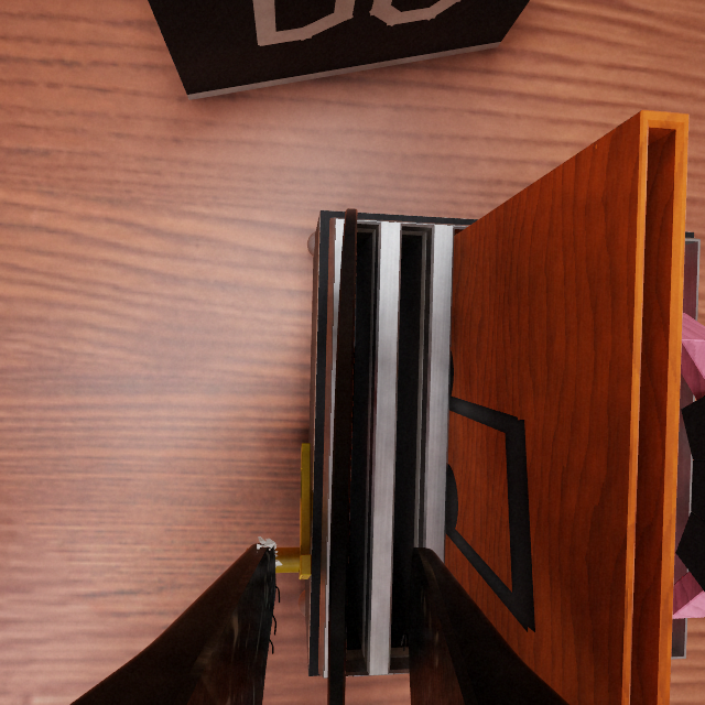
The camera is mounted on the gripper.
Depth of the record @ x=342, y=446 from the viewer?
(a) 8.1 cm
(b) 17.4 cm
Answer: a
Depth of the spot at x=659, y=62 from the viewer?
(a) 34.4 cm
(b) 23.9 cm
(c) 71.0 cm
(d) 49.4 cm
Answer: b
Depth of the sleeve @ x=522, y=549 from the viewer?
(a) 11.5 cm
(b) 38.4 cm
(c) 21.0 cm
Answer: a
